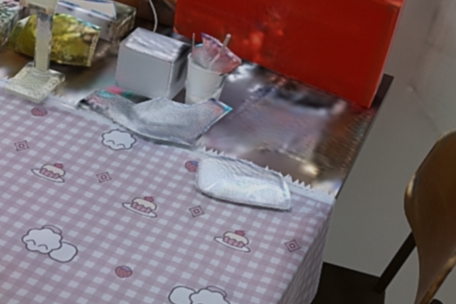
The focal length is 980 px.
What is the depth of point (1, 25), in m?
1.786
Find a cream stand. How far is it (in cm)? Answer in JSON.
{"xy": [32, 81], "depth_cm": 171.7}
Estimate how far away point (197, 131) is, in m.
1.657
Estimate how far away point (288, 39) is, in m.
1.865
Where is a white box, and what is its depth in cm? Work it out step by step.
Location: (149, 53)
Edges: (142, 94), (162, 34)
Apparent size = sqrt((162 - 142)**2 + (94 - 34)**2) = 63 px
Real size ~ 11.4 cm
Depth = focal length * real size / apparent size = 980 * 11.4 / 63 = 177.3 cm
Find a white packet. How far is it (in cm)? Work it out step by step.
Location: (250, 181)
Edges: (196, 172), (288, 190)
Apparent size = sqrt((288 - 196)**2 + (190 - 172)**2) = 94 px
Real size ~ 14.9 cm
Depth = focal length * real size / apparent size = 980 * 14.9 / 94 = 155.3 cm
